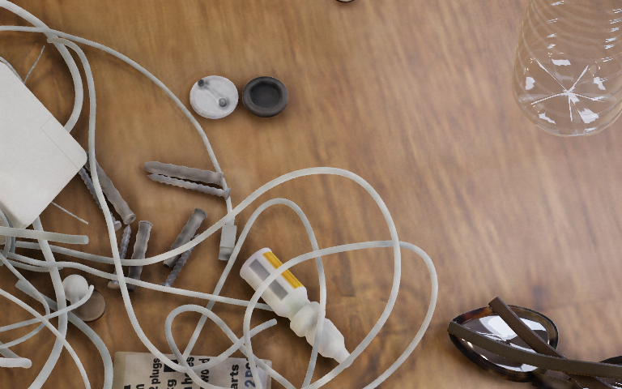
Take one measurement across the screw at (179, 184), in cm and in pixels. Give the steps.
Real size ~ 4.4 cm
Endpoints: (151, 179), (229, 194)
Size in pixels = sqrt((229 - 151)**2 + (194 - 179)**2) = 79 px
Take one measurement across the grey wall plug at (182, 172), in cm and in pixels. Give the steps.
Real size ~ 4.3 cm
Endpoints: (144, 166), (222, 179)
Size in pixels = sqrt((222 - 144)**2 + (179 - 166)**2) = 79 px
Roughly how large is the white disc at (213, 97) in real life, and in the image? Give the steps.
Real size ~ 2.7 cm
Endpoints: (189, 97), (237, 97)
Size in pixels = 237 - 189 = 48 px
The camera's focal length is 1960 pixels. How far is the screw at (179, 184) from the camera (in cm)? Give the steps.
Distance from the camera = focal length * real size / size in pixels = 1960 * 4.4 / 79 = 109.2 cm
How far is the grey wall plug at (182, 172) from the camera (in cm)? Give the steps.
Distance from the camera = focal length * real size / size in pixels = 1960 * 4.3 / 79 = 106.7 cm
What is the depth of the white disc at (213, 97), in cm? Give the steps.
Distance from the camera = focal length * real size / size in pixels = 1960 * 2.7 / 48 = 110.2 cm
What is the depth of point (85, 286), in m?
1.01
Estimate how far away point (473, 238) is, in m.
1.05
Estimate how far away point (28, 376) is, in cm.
99.6
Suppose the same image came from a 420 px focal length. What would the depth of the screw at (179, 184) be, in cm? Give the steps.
Distance from the camera = focal length * real size / size in pixels = 420 * 4.4 / 79 = 23.4 cm
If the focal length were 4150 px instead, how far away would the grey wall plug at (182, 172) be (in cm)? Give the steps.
Distance from the camera = focal length * real size / size in pixels = 4150 * 4.3 / 79 = 225.9 cm
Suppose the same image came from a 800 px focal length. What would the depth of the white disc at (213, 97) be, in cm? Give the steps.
Distance from the camera = focal length * real size / size in pixels = 800 * 2.7 / 48 = 45.0 cm
